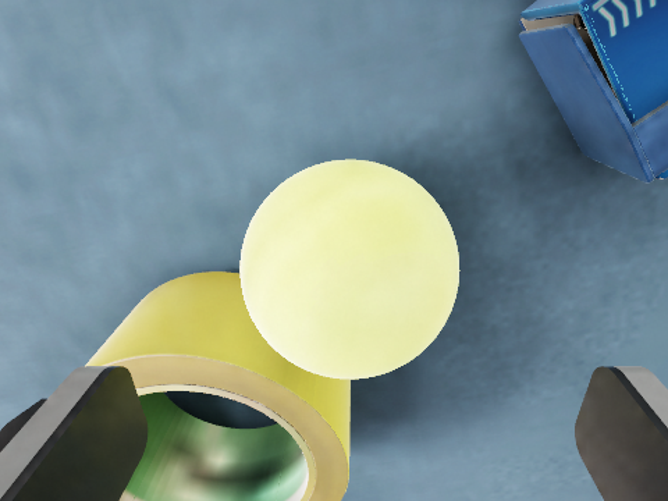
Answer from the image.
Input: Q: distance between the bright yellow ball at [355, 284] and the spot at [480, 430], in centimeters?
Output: About 15.3 centimeters.
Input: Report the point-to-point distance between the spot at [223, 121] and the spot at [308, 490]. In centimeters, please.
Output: About 13.3 centimeters.
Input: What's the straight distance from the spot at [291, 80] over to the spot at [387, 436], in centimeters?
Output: About 17.1 centimeters.
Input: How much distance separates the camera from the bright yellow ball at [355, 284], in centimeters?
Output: About 9.1 centimeters.
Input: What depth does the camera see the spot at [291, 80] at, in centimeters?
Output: About 13.0 centimeters.
